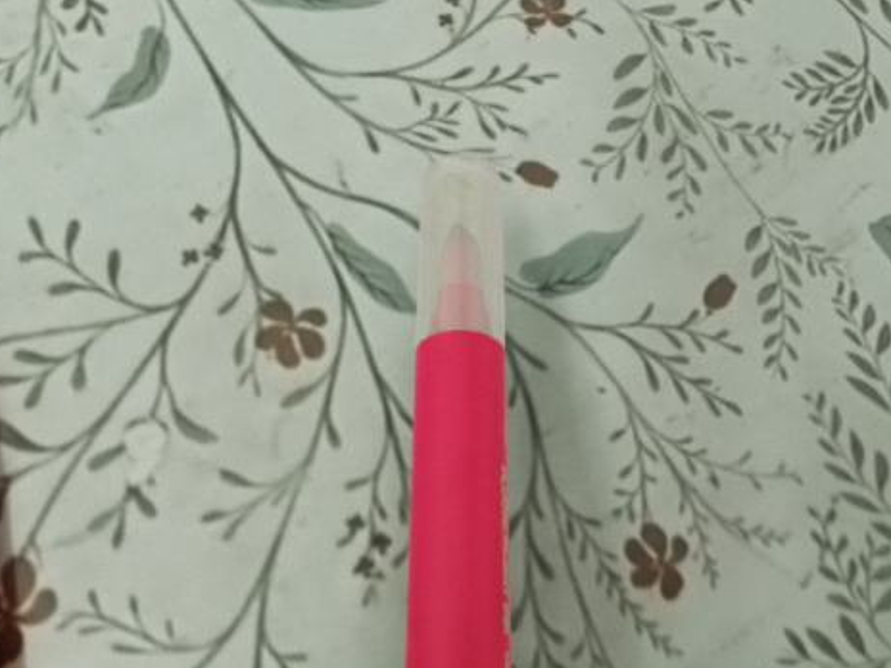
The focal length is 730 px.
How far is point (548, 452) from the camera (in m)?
0.155
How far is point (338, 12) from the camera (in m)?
0.179
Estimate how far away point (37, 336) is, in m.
0.151
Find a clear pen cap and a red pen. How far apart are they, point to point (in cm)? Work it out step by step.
Clear pen cap: at (448, 215), depth ≈ 12.6 cm
Red pen: at (469, 655), depth ≈ 9.8 cm
Difference in the image plane ≈ 6.7 cm
Depth difference = 12.6 - 9.8 = 2.8 cm
Distance = √(difference in the image plane² + depth difference²) = √(6.7² + 2.8²) = 7.3 cm
